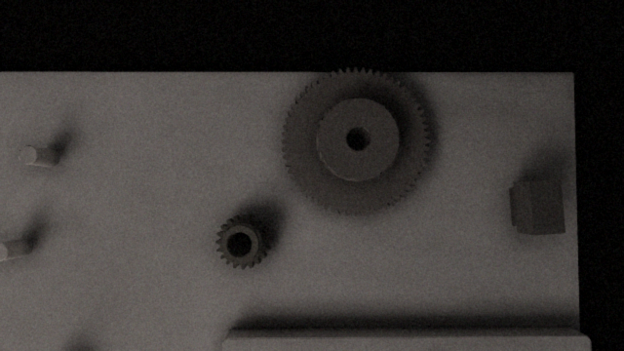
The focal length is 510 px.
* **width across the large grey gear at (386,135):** 6 centimetres
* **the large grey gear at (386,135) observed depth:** 20 centimetres
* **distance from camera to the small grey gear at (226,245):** 20 centimetres
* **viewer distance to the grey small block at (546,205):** 20 centimetres
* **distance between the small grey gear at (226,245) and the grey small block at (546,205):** 13 centimetres
